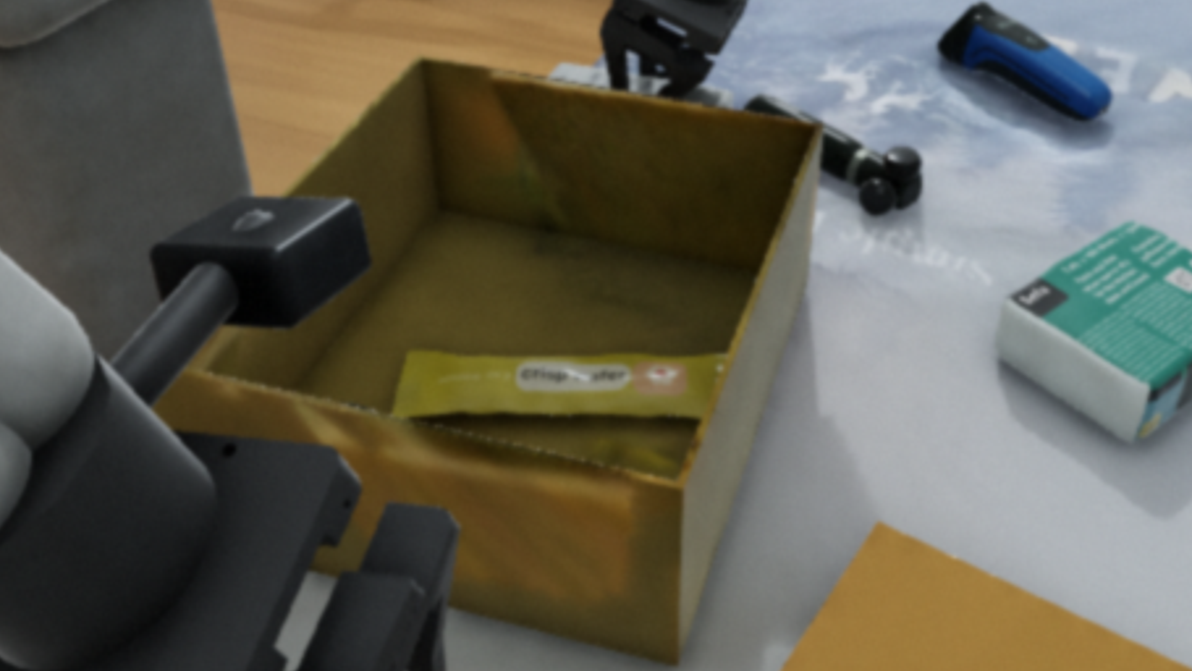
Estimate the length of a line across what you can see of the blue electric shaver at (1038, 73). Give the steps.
True size ~ 13.5 cm
Opposite edges: (954, 23), (1102, 112)
Size in the image = sqrt((1102 - 954)**2 + (112 - 23)**2) = 173 px
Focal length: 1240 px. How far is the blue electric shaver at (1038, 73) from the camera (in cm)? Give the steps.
Distance from the camera = focal length * true size / size in the image = 1240 * 13.5 / 173 = 96.8 cm
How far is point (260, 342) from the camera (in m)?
0.621
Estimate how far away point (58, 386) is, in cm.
24.9
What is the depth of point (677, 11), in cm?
69.7
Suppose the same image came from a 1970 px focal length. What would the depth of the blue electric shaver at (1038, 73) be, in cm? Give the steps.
Distance from the camera = focal length * true size / size in the image = 1970 * 13.5 / 173 = 153.7 cm
